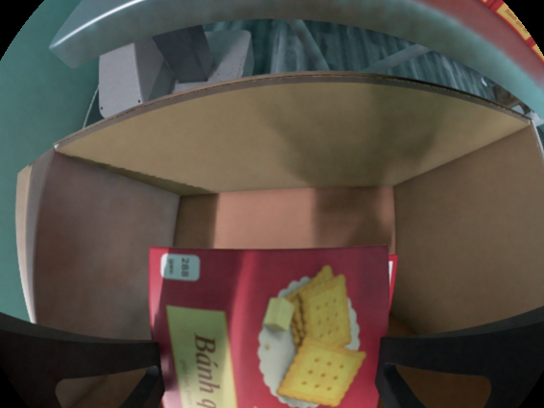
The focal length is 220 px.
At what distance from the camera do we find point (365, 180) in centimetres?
33.3

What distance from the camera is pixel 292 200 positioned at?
1.264 feet

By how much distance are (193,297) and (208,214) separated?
32.9 centimetres

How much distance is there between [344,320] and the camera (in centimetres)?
6.4

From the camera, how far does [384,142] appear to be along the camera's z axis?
0.580 ft

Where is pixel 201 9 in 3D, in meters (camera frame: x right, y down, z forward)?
(-0.037, -0.104, 0.078)

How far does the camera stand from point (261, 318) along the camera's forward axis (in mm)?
64

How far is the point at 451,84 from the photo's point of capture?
96.8 cm

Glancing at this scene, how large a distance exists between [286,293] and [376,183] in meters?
0.36

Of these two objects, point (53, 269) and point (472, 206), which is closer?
point (53, 269)

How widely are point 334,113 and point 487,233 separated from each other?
0.710 ft

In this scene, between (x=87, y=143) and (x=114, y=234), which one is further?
(x=114, y=234)

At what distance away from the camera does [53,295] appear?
11.3 cm

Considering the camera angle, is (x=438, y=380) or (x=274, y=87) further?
(x=438, y=380)

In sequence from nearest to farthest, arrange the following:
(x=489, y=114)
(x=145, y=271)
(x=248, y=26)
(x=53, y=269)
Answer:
1. (x=489, y=114)
2. (x=53, y=269)
3. (x=145, y=271)
4. (x=248, y=26)

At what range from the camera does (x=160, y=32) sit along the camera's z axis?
0.09 metres

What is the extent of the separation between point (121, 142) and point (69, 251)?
0.400 ft

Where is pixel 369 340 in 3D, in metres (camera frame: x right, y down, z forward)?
(0.036, 0.049, 0.062)

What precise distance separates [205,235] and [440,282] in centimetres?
39.6

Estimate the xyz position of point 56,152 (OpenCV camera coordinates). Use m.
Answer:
(-0.185, -0.047, 0.115)

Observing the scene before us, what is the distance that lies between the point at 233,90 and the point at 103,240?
0.22 meters

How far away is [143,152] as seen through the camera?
0.534 ft

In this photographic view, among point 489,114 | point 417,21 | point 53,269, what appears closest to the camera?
point 417,21
